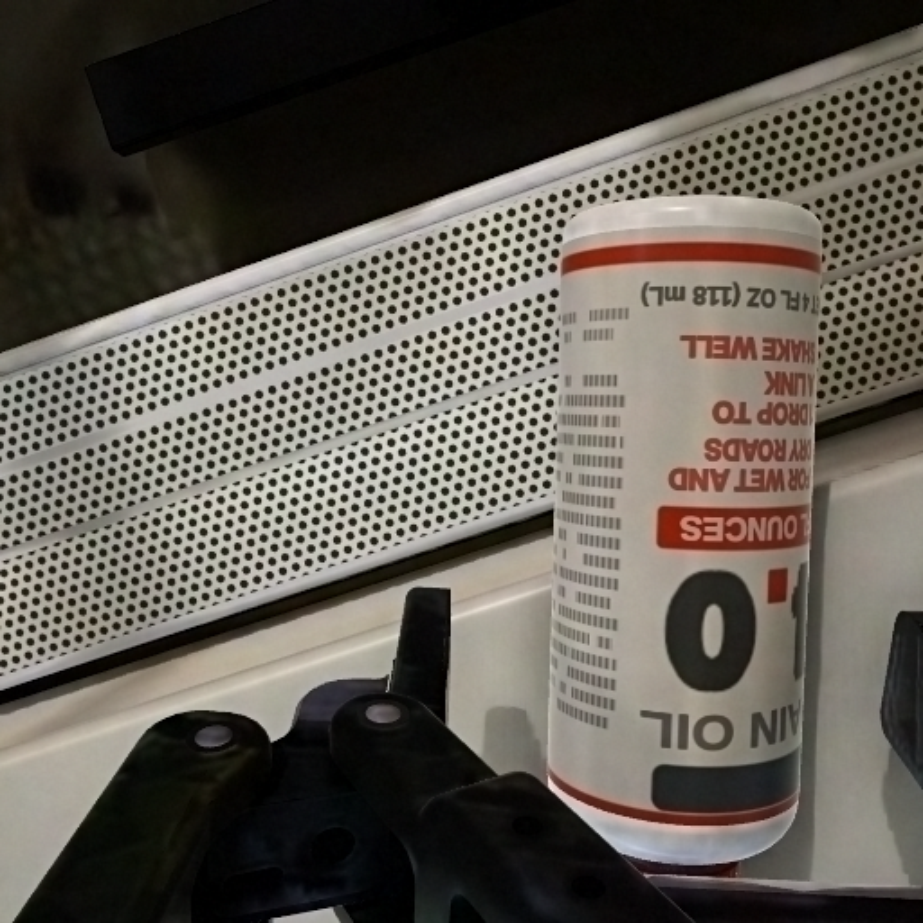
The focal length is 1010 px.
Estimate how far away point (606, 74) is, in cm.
94.9
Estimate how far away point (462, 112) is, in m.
0.957
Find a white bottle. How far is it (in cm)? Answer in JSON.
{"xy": [684, 419], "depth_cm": 14.8}
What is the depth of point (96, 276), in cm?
98.0
